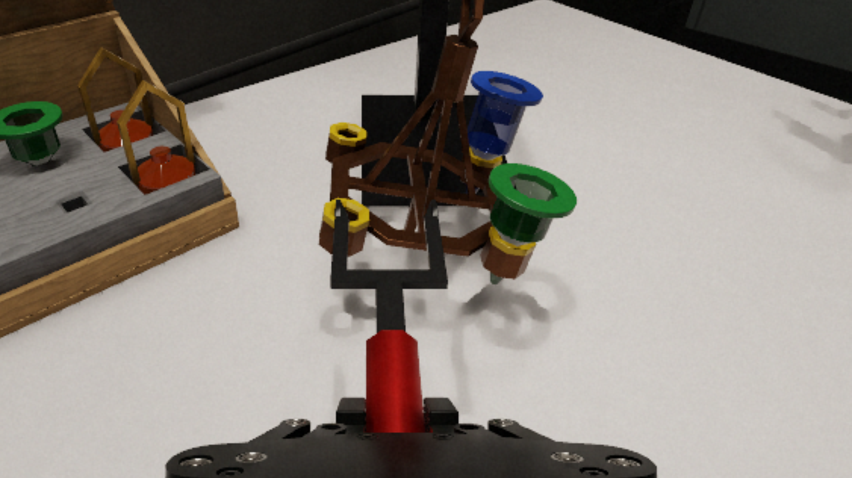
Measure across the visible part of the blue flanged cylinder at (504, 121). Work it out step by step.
Real span ≈ 5.0 cm
Opposite edges: (502, 154), (507, 74)
Span in the image = √((507 − 502)² + (154 − 74)²) = 80 px
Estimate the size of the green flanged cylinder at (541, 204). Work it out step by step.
Real span ≈ 4.0 cm
Opposite edges: (493, 204), (576, 204)
Span in the image = 576 − 493 = 83 px
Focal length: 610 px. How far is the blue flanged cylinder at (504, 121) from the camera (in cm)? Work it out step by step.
Distance from the camera = focal length × real span ÷ span in the image = 610 × 5.0 ÷ 80 = 38.1 cm
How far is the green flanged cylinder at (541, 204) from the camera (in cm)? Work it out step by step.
Distance from the camera = focal length × real span ÷ span in the image = 610 × 4.0 ÷ 83 = 29.4 cm
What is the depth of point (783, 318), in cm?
35.7
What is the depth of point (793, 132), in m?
0.530
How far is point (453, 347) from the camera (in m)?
0.337
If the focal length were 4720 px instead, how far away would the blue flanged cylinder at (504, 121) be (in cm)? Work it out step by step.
Distance from the camera = focal length × real span ÷ span in the image = 4720 × 5.0 ÷ 80 = 295.0 cm
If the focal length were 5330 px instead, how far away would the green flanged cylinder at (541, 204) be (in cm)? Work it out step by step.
Distance from the camera = focal length × real span ÷ span in the image = 5330 × 4.0 ÷ 83 = 256.9 cm
